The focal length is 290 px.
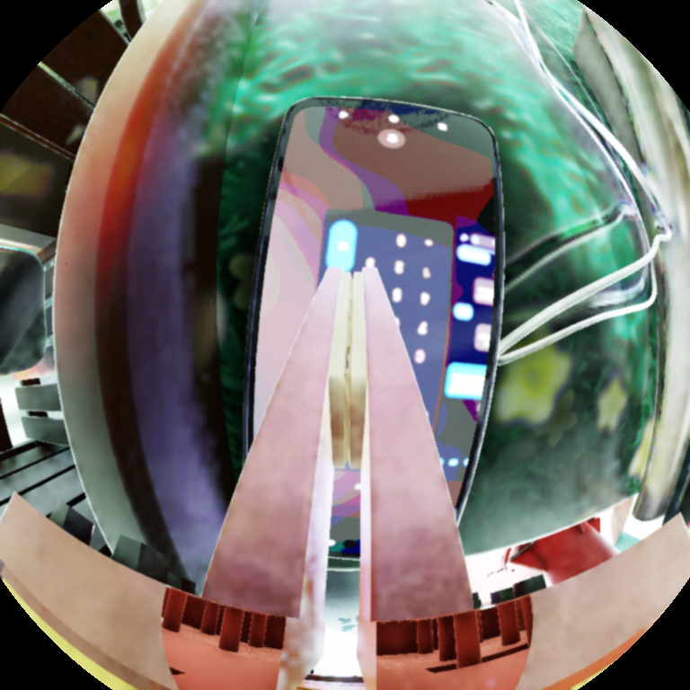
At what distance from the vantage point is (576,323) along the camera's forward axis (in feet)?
0.278

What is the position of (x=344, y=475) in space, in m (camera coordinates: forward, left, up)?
(0.083, 0.000, -0.041)

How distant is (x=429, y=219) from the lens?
7.7 cm

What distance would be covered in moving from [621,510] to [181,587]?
863 mm

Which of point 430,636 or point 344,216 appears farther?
point 344,216

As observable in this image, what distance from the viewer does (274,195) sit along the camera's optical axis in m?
0.079

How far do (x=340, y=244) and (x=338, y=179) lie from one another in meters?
0.022

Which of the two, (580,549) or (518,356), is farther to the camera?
(580,549)

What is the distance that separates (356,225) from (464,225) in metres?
0.033

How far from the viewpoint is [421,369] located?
8.0 cm

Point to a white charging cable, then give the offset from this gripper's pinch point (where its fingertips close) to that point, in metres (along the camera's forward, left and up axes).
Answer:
[621, 275], offset (-0.008, -0.096, 0.016)

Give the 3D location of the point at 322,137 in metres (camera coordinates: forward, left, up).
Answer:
(0.077, 0.007, 0.068)

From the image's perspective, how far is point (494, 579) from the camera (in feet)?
1.281

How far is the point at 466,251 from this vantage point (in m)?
0.078

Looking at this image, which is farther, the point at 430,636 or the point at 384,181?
the point at 384,181

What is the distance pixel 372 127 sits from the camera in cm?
7.6

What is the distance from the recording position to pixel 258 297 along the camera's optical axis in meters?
0.081

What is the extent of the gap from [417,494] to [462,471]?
74 mm
